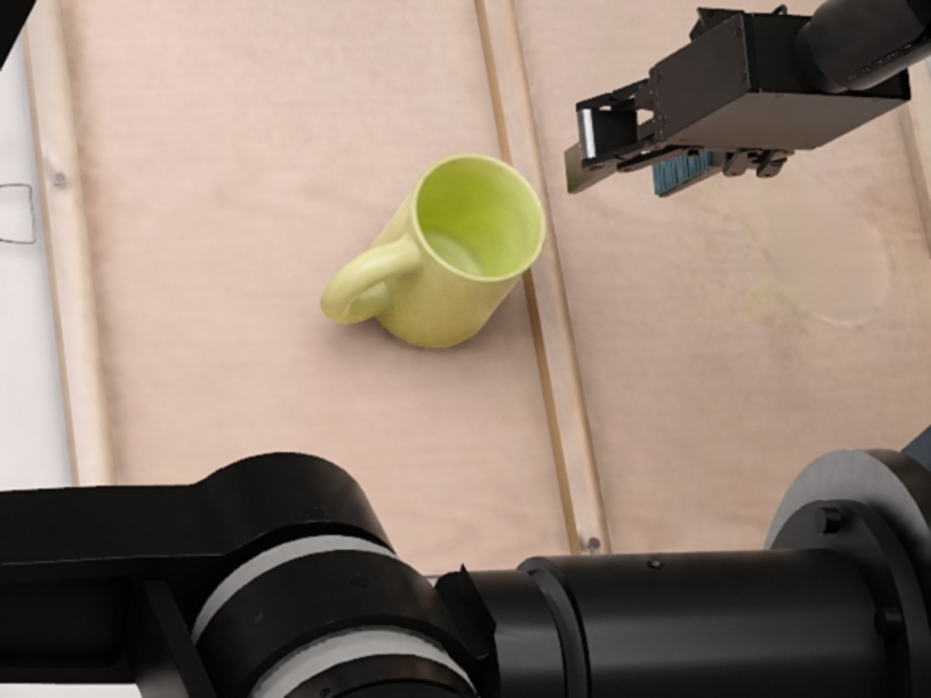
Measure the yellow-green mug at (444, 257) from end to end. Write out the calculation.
True span ≈ 11.7 cm
Opposite edges: (385, 327), (519, 172)
Span in pixels = √((519 − 385)² + (327 − 172)²) = 205 px
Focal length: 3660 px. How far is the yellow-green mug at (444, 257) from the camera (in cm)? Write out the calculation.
Depth = focal length × true span / span in pixels = 3660 × 11.7 / 205 = 208.9 cm
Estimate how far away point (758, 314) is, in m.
2.143
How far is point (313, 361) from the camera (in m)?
2.029
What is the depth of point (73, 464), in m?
1.945
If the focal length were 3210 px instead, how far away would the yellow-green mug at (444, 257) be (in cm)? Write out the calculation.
Depth = focal length × true span / span in pixels = 3210 × 11.7 / 205 = 183.2 cm
